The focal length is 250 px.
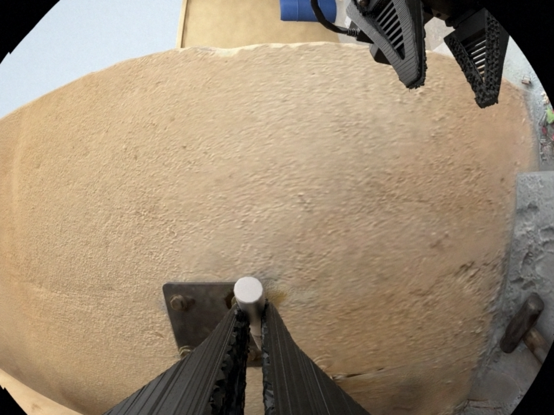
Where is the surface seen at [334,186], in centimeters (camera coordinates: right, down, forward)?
(5.9, -2.2, 25.2)

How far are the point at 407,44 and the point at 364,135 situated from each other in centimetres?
15.3

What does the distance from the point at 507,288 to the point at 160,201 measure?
52.7cm

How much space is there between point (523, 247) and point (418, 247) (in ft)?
0.71

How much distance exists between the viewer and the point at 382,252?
0.26 metres

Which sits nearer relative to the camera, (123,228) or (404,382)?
(123,228)

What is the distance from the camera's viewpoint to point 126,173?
24.5 cm

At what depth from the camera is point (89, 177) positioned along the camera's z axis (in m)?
0.24

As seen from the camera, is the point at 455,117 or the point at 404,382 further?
the point at 404,382

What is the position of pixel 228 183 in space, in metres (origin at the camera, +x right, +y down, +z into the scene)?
(-0.050, -0.025, 0.250)

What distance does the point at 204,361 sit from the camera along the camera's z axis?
49 millimetres

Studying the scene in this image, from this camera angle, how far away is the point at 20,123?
9.21 inches

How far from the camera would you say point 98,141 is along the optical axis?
0.24m

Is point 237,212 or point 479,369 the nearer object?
point 237,212

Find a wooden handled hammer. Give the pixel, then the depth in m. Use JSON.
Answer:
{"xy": [513, 333], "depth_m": 0.220}

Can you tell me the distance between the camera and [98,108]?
239 millimetres

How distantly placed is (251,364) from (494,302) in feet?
1.27

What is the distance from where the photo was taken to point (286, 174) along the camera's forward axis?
250 mm
